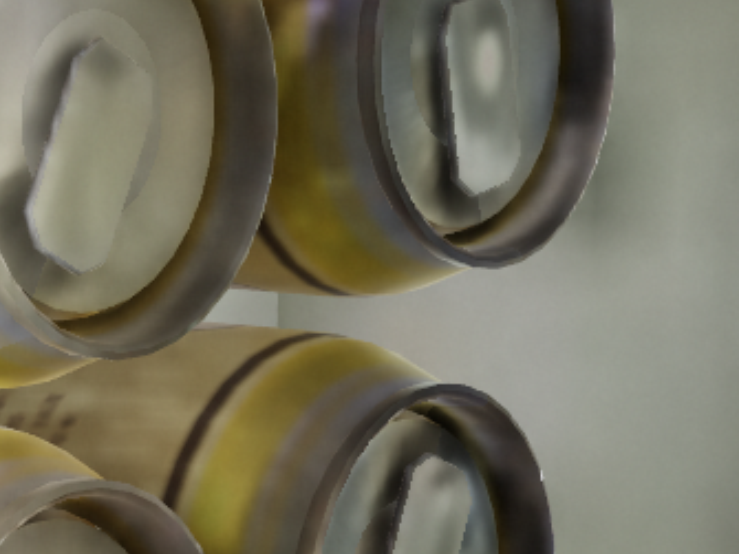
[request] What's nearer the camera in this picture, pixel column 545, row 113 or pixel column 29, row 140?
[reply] Pixel column 29, row 140
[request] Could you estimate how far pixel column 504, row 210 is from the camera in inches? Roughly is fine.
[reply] 20 inches
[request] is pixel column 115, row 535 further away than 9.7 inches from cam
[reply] Yes
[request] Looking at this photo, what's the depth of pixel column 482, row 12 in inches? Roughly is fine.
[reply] 20 inches
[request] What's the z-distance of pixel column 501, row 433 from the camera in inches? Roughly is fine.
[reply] 20 inches
